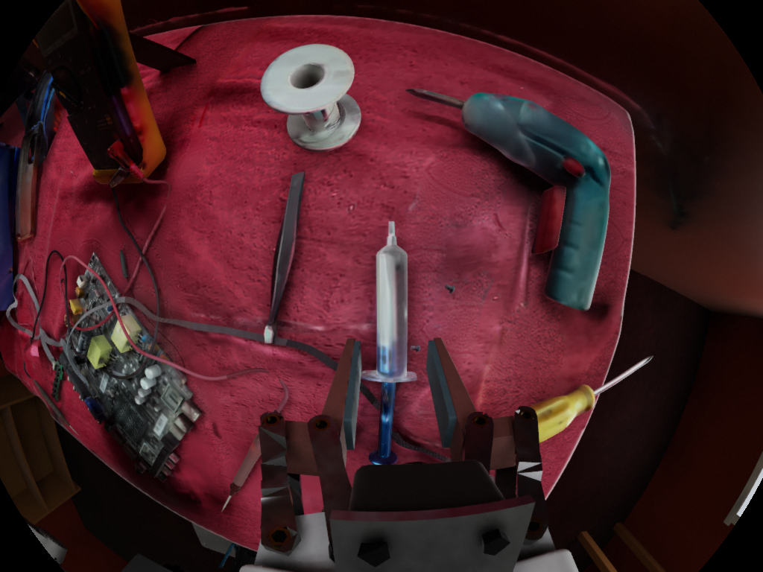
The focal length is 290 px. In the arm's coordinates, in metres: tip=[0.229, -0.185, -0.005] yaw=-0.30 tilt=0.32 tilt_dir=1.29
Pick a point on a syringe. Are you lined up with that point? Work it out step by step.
Syringe: at (386, 354)
Where the gripper would land: (393, 350)
Offset right in the picture ≈ -0.004 m
Offset up in the picture ≈ -0.003 m
Picture right, in the arm's axes = (cos(yaw), sin(yaw)) = (cos(-0.30), sin(-0.30)) = (0.955, -0.296)
Picture up, in the arm's axes = (-sin(yaw), cos(yaw)) = (0.296, 0.955)
Move = offset right * picture right + offset up * picture up = -0.004 * (0.955, -0.296) + (-0.003) * (0.296, 0.955) = (-0.005, -0.002) m
New position = tip + move = (0.229, -0.185) + (-0.005, -0.002) = (0.224, -0.187) m
Length of the move = sqrt((-0.005)^2 + (-0.002)^2) = 0.005 m
Lined up (within 0.02 m)? 0.005 < 0.02, so yes
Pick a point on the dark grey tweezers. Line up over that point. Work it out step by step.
Dark grey tweezers: at (290, 208)
Where the gripper would land: (393, 350)
Offset right in the picture ≈ -0.066 m
Offset up in the picture ≈ 0.087 m
Picture right, in the arm's axes = (cos(yaw), sin(yaw)) = (cos(-0.30), sin(-0.30)) = (0.955, -0.296)
Picture up, in the arm's axes = (-sin(yaw), cos(yaw)) = (0.296, 0.955)
Move = offset right * picture right + offset up * picture up = -0.066 * (0.955, -0.296) + 0.087 * (0.296, 0.955) = (-0.037, 0.103) m
New position = tip + move = (0.229, -0.185) + (-0.037, 0.103) = (0.192, -0.082) m
Length of the move = sqrt((-0.037)^2 + 0.103^2) = 0.109 m
Lined up before moving (within 0.02 m)? 0.109 >= 0.02, so no
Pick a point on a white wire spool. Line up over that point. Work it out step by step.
White wire spool: at (328, 110)
Where the gripper would land: (393, 350)
Offset right in the picture ≈ -0.039 m
Offset up in the picture ≈ 0.146 m
Picture right, in the arm's axes = (cos(yaw), sin(yaw)) = (cos(-0.30), sin(-0.30)) = (0.955, -0.296)
Picture up, in the arm's axes = (-sin(yaw), cos(yaw)) = (0.296, 0.955)
Move = offset right * picture right + offset up * picture up = -0.039 * (0.955, -0.296) + 0.146 * (0.296, 0.955) = (0.006, 0.151) m
New position = tip + move = (0.229, -0.185) + (0.006, 0.151) = (0.235, -0.034) m
Length of the move = sqrt(0.006^2 + 0.151^2) = 0.151 m
Lined up before moving (within 0.02 m)? 0.151 >= 0.02, so no
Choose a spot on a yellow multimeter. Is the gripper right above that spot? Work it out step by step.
Yellow multimeter: at (103, 133)
Where the gripper would land: (393, 350)
Offset right in the picture ≈ -0.211 m
Offset up in the picture ≈ 0.151 m
Picture right, in the arm's axes = (cos(yaw), sin(yaw)) = (cos(-0.30), sin(-0.30)) = (0.955, -0.296)
Picture up, in the arm's axes = (-sin(yaw), cos(yaw)) = (0.296, 0.955)
Move = offset right * picture right + offset up * picture up = -0.211 * (0.955, -0.296) + 0.151 * (0.296, 0.955) = (-0.157, 0.207) m
New position = tip + move = (0.229, -0.185) + (-0.157, 0.207) = (0.072, 0.022) m
Length of the move = sqrt((-0.157)^2 + 0.207^2) = 0.260 m
Lined up (within 0.02 m)? 0.260 >= 0.02, so no
